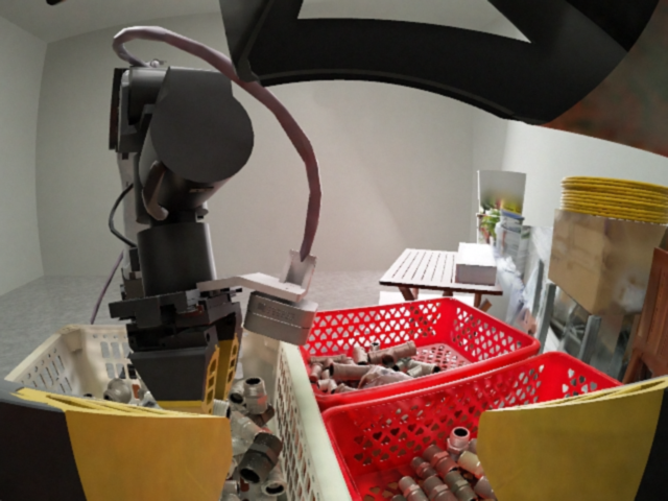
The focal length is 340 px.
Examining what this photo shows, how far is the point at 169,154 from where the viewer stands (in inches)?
5.58

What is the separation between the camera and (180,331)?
0.647 ft

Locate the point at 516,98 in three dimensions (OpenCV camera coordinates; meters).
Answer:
(0.010, -0.008, 0.015)

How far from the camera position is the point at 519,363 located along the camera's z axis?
0.352m

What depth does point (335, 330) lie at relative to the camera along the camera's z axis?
548mm

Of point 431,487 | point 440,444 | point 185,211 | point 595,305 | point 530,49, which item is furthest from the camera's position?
point 595,305

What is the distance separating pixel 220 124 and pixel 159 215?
68 millimetres

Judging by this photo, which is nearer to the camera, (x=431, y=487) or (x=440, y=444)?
(x=431, y=487)

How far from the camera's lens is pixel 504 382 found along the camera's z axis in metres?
0.342

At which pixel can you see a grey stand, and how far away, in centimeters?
[589, 330], 70.3 centimeters

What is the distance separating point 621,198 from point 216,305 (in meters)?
0.983

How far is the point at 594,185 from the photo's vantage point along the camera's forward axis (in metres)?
0.724

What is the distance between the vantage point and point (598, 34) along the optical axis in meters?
0.024

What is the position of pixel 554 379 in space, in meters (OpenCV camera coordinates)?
(0.297, 0.174, 0.361)

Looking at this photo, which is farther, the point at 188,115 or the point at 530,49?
the point at 188,115

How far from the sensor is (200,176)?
0.494 feet

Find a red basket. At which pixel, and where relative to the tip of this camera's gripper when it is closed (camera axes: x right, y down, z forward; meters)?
[341, 421], offset (0.002, 0.109, 0.208)

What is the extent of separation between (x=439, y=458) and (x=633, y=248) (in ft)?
2.679

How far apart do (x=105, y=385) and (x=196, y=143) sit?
39.3 cm

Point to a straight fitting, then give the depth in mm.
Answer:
(265,457), 240 mm
